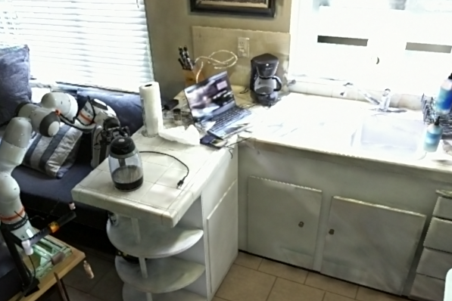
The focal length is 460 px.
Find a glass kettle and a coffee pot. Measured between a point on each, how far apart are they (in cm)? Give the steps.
Glass kettle: at (122, 177), depth: about 213.3 cm
Coffee pot: at (261, 85), depth: about 274.9 cm
Difference across the image: about 97.2 cm
Depth difference = 274.9 - 213.3 = 61.6 cm
Straight-line distance = sqrt(difference across the image^2 + depth difference^2) = sqrt(97.2^2 + 61.6^2) = 115.1 cm
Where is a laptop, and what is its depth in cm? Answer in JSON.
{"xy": [211, 97], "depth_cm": 266.1}
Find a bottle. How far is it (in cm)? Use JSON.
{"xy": [445, 86], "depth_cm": 234.0}
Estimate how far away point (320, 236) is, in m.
2.70
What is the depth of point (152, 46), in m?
3.19
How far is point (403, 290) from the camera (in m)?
2.64
